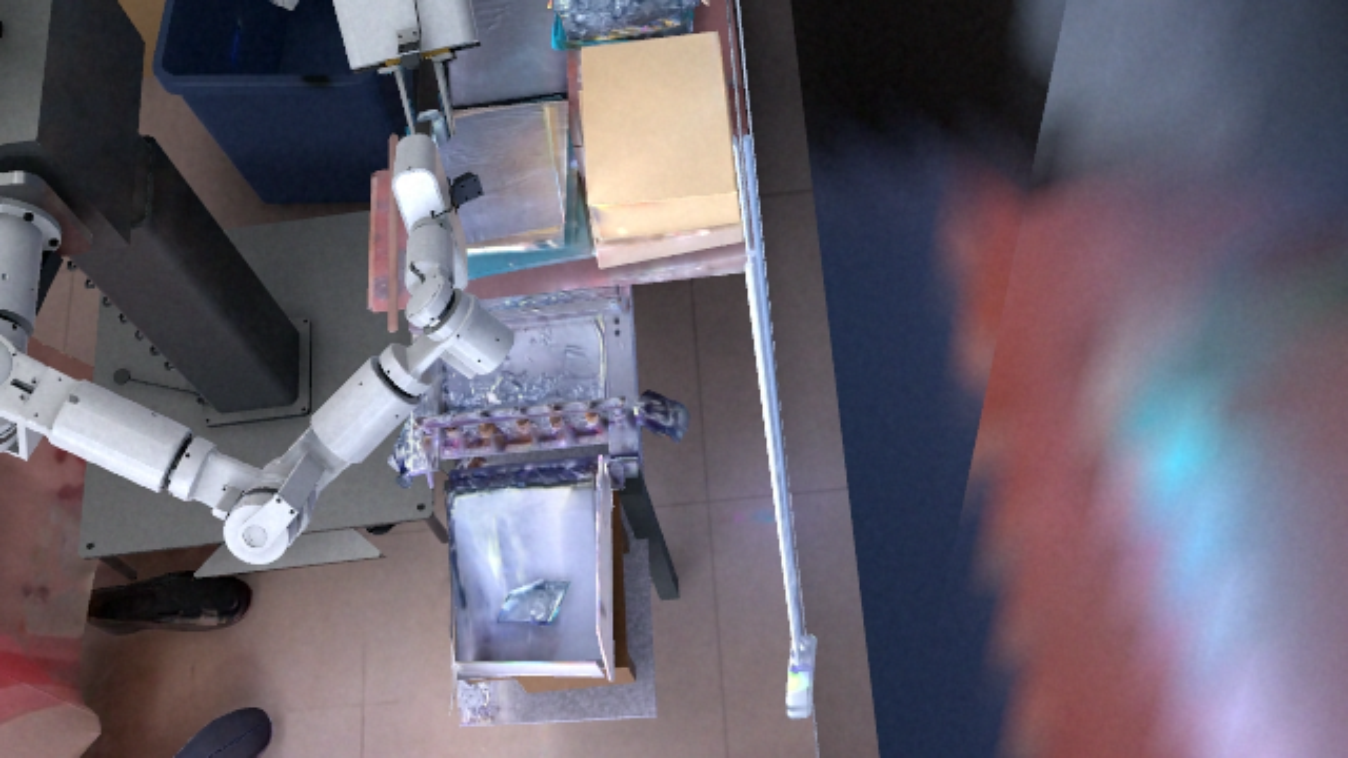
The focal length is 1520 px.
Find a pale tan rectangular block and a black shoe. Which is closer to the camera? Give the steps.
Pale tan rectangular block: at (660, 125), depth ≈ 207.0 cm
Black shoe: at (180, 611), depth ≈ 258.0 cm
Depths: 207.0 < 258.0
Closer: pale tan rectangular block
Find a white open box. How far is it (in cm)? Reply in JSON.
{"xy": [605, 590], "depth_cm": 198.2}
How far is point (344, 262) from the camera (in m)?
2.57
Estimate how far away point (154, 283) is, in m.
2.06
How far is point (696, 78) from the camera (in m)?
2.09
